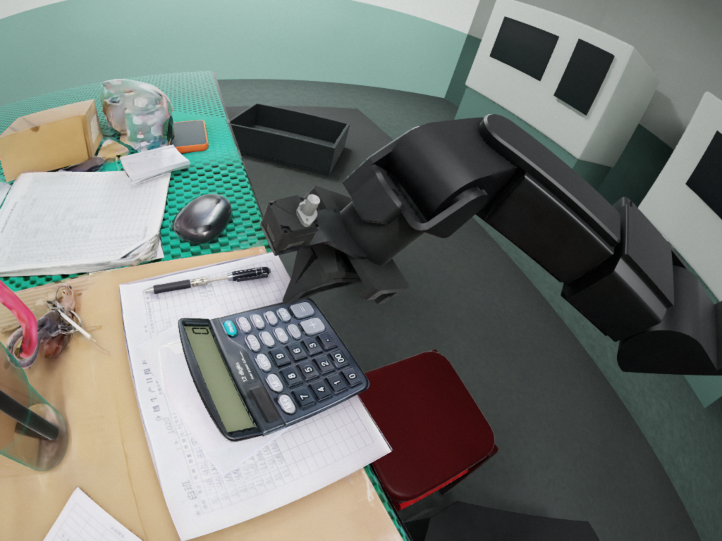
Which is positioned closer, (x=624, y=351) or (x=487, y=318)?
(x=624, y=351)

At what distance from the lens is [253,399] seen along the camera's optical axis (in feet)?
0.819

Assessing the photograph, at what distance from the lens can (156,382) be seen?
25.7cm

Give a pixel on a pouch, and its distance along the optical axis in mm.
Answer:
(122,103), 456 mm

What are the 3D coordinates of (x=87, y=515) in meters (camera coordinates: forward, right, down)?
(0.156, -0.218, 0.196)

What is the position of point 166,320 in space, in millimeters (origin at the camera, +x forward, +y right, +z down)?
(303, -197, 50)

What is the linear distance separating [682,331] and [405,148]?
11.36 inches

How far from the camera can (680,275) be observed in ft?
0.762

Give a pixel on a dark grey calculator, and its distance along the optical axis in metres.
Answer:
(288, 344), 0.299 metres

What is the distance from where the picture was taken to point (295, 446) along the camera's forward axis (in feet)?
0.829

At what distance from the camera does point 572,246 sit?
0.242m

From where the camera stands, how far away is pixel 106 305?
0.298 metres

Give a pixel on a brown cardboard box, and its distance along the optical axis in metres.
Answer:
[49, 135], 0.376 metres

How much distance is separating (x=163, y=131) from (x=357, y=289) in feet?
3.465

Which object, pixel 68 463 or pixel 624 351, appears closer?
pixel 68 463

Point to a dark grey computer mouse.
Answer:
[201,227]

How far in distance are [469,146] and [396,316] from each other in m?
1.215

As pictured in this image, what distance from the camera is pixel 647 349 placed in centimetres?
23.6

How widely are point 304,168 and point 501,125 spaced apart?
196.9cm

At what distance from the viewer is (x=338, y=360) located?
30.6cm

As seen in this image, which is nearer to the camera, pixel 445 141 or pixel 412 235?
pixel 445 141
